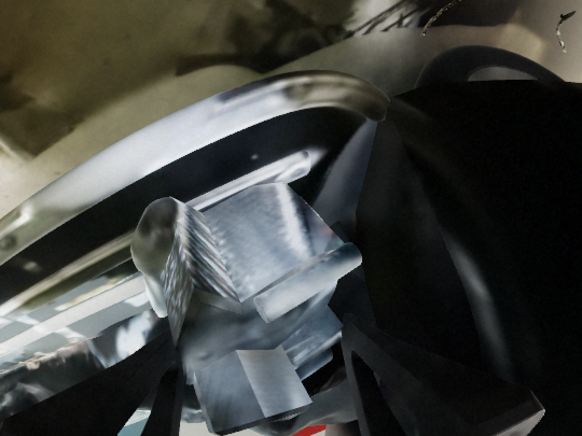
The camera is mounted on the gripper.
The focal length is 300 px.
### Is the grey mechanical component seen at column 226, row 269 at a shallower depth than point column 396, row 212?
Yes

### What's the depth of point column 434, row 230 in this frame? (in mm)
95 mm

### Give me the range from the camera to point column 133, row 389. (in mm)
57 mm

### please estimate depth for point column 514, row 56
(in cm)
40.2 cm

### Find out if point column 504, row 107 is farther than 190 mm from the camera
No

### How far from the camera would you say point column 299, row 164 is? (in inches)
5.5 in

